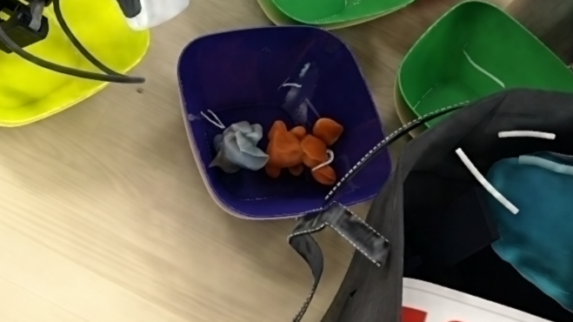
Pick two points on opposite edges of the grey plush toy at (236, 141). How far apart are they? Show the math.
Physical size ≈ 4.8 cm
Endpoints: (234, 123), (239, 169)
Size in the image = sqrt((239 - 234)^2 + (169 - 123)^2) = 46 px
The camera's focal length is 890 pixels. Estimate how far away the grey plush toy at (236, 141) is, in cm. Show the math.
Distance from the camera = focal length * physical size / size in the image = 890 * 4.8 / 46 = 92.9 cm
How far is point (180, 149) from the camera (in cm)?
89.0
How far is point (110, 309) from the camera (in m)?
0.804
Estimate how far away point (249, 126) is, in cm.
88.4
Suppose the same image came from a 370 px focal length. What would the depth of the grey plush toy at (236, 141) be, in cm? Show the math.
Distance from the camera = focal length * physical size / size in the image = 370 * 4.8 / 46 = 38.6 cm
